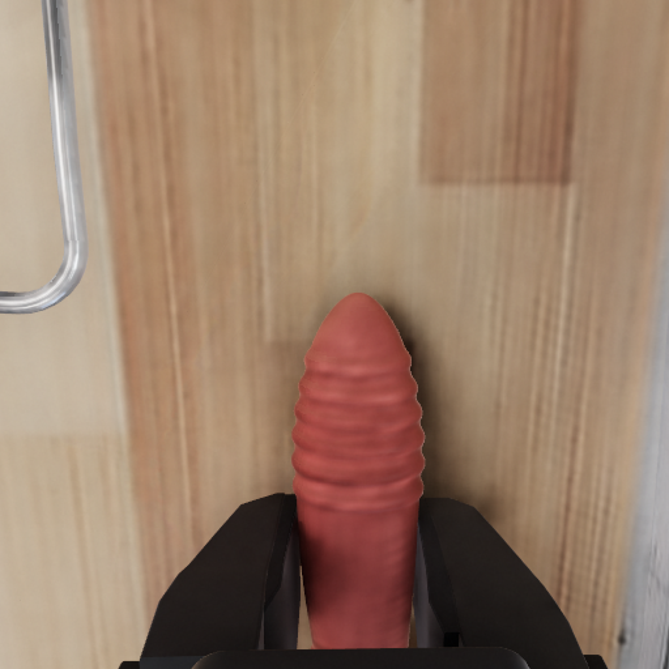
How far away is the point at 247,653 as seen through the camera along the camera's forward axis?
0.043 meters

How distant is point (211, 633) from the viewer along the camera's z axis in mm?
69

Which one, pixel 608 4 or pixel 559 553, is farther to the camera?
pixel 559 553

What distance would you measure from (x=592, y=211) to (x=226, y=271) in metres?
0.072

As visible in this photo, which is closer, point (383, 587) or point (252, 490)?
point (383, 587)

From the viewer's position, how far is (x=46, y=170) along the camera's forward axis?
0.341ft

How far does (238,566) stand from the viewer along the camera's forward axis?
84mm

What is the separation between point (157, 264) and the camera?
0.108 meters

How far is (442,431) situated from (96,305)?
75mm

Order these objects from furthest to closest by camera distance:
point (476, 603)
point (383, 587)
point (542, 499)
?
point (542, 499), point (383, 587), point (476, 603)

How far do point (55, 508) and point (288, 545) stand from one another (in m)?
0.061

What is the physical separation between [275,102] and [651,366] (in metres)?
0.092

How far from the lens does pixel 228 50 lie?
0.319ft

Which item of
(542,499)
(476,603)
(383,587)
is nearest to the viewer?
(476,603)

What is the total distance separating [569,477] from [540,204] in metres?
0.059

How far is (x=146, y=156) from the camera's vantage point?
4.04 inches

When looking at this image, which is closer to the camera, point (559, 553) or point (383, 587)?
point (383, 587)

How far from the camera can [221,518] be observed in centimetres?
12.2

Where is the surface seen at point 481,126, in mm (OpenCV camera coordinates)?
(28, -39, 99)

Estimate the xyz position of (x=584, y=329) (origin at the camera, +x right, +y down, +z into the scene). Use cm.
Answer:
(5.1, -0.1, 10.8)

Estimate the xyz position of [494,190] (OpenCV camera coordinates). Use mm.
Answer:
(31, -28, 102)

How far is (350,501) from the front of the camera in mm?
94

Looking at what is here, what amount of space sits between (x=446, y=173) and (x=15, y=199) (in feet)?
0.272
